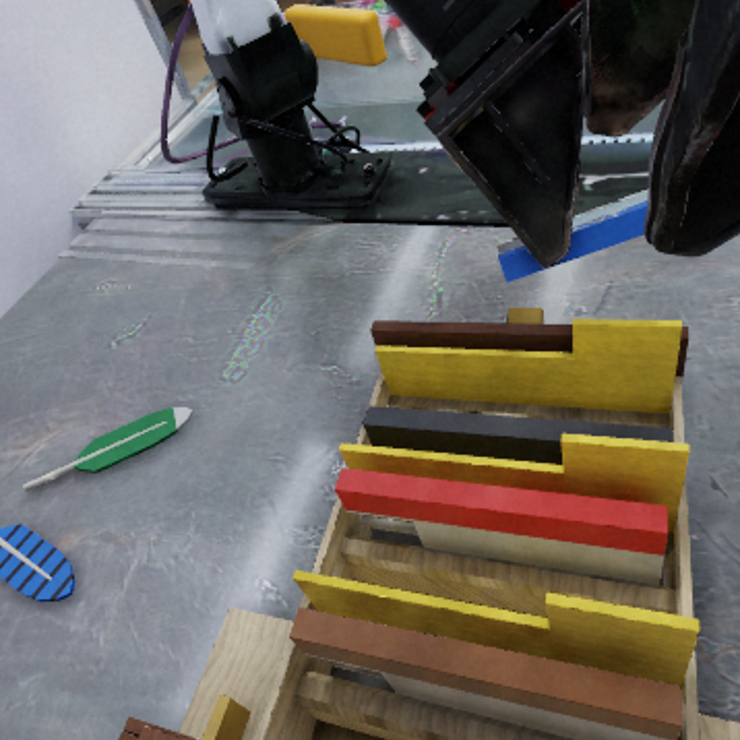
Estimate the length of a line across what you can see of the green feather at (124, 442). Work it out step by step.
True size ≈ 13.4 cm
Edges: (23, 489), (192, 411)
Size in the image = √((192 − 23)² + (489 − 411)²) = 186 px
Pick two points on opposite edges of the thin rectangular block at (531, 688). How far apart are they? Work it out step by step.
True size ≈ 13.9 cm
Edges: (291, 626), (682, 727)
Size in the image = √((682 − 291)² + (727 − 626)²) = 404 px
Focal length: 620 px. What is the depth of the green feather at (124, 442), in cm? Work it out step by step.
Distance = focal length × true size ÷ size in the image = 620 × 13.4 ÷ 186 = 44.7 cm
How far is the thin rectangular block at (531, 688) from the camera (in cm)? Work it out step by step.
Distance = focal length × true size ÷ size in the image = 620 × 13.9 ÷ 404 = 21.3 cm
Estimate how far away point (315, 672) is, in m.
0.278
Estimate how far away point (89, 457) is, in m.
0.457
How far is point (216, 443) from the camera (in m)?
0.441
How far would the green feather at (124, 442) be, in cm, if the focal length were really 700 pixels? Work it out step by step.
Distance = focal length × true size ÷ size in the image = 700 × 13.4 ÷ 186 = 50.4 cm
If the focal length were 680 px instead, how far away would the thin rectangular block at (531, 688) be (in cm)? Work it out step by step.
Distance = focal length × true size ÷ size in the image = 680 × 13.9 ÷ 404 = 23.4 cm
